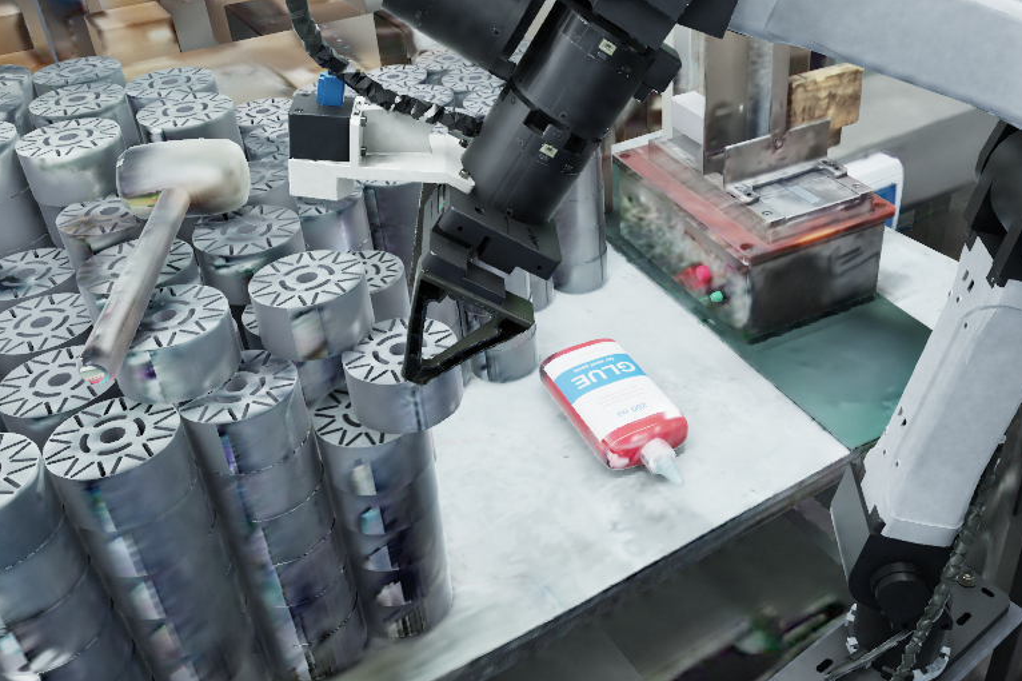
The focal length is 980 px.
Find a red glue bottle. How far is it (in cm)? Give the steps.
Pixel: (578, 375)
Edges: (580, 434), (648, 378)
Span in pixels = √((648 − 580)² + (434 − 378)²) = 88 px
Physical span ≈ 8.8 cm
Distance from the camera = focal length × physical span ÷ span in pixels = 980 × 8.8 ÷ 88 = 98.0 cm
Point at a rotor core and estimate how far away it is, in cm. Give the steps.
Pixel: (331, 283)
Edges: (254, 317), (369, 294)
Span in pixels = √((369 − 254)² + (317 − 294)²) = 117 px
Physical span ≈ 7.3 cm
Distance from the camera = focal length × physical span ÷ span in pixels = 980 × 7.3 ÷ 117 = 61.1 cm
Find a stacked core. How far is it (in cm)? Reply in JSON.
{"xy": [124, 548], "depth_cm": 57.4}
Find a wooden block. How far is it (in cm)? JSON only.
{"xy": [814, 95], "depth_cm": 103.5}
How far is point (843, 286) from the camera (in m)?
1.073
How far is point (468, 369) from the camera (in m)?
1.035
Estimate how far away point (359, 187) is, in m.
0.859
